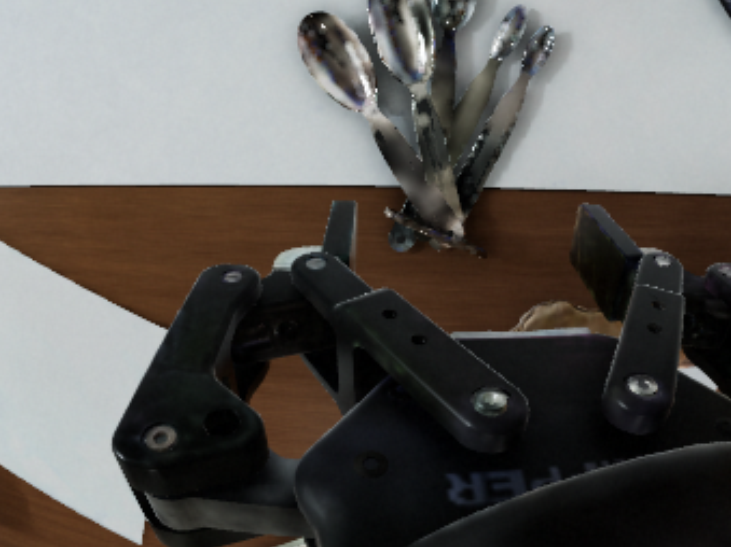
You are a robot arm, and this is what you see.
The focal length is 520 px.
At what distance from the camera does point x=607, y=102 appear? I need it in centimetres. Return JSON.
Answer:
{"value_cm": 21.6}
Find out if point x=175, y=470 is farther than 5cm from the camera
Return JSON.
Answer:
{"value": true}
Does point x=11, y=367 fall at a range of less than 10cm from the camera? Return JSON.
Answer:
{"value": false}
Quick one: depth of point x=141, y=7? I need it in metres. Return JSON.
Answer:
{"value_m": 0.221}
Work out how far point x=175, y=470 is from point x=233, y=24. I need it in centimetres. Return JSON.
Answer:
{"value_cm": 21.1}
